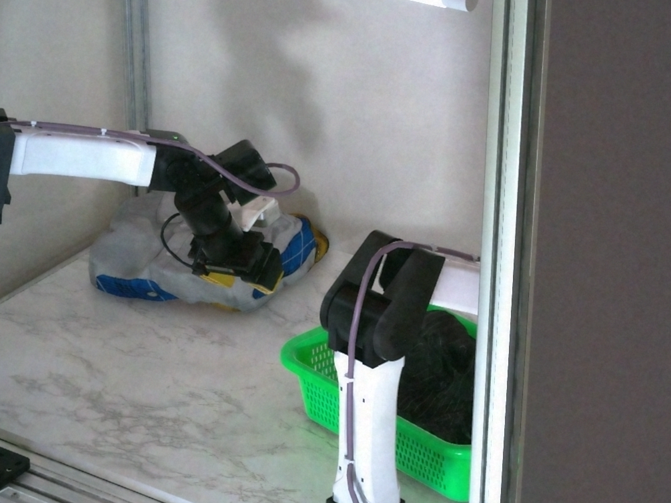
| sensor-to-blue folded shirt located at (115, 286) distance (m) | 2.9 |
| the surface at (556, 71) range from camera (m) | 1.5 |
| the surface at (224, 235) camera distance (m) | 2.4 |
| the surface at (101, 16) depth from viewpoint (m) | 3.0 |
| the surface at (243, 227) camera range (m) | 2.5 |
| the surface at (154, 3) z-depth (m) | 3.0 |
